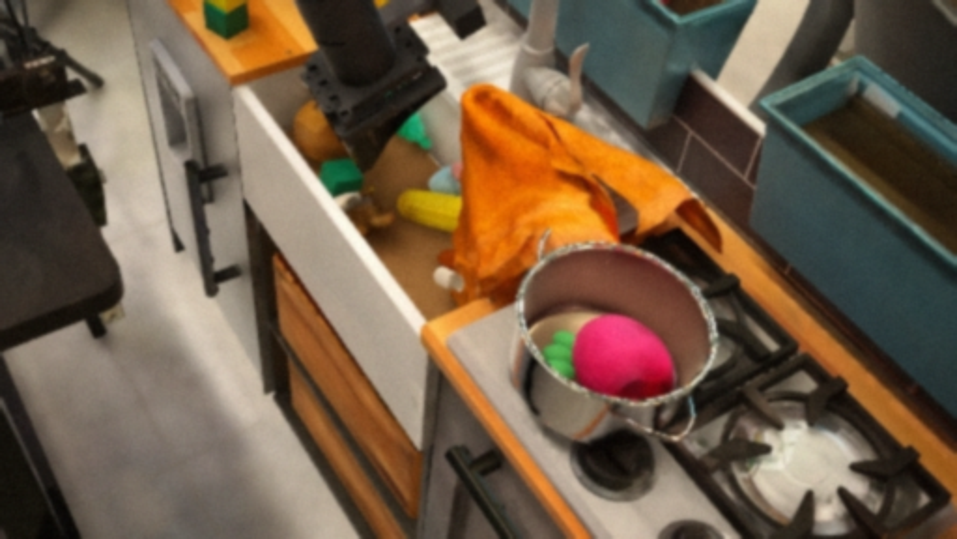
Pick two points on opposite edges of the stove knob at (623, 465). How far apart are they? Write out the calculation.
Actual size ≈ 4.9 cm
Edge pixels: (581, 468), (655, 463)
Size in the image = sqrt((655 - 581)^2 + (468 - 463)^2) = 74 px
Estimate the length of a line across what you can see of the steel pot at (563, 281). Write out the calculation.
Actual size ≈ 13.7 cm
Edge pixels: (586, 443), (635, 247)
Size in the image = sqrt((635 - 586)^2 + (443 - 247)^2) = 202 px
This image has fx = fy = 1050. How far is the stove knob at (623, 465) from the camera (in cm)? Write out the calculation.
Distance from the camera = focal length * actual size / size in the image = 1050 * 4.9 / 74 = 69.5 cm
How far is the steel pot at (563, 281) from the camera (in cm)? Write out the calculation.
Distance from the camera = focal length * actual size / size in the image = 1050 * 13.7 / 202 = 71.2 cm
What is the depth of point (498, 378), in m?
0.726
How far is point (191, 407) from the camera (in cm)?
137.6
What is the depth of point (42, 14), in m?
1.901
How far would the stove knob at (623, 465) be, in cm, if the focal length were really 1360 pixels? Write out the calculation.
Distance from the camera = focal length * actual size / size in the image = 1360 * 4.9 / 74 = 90.1 cm
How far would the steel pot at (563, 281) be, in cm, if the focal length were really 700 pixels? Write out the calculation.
Distance from the camera = focal length * actual size / size in the image = 700 * 13.7 / 202 = 47.5 cm
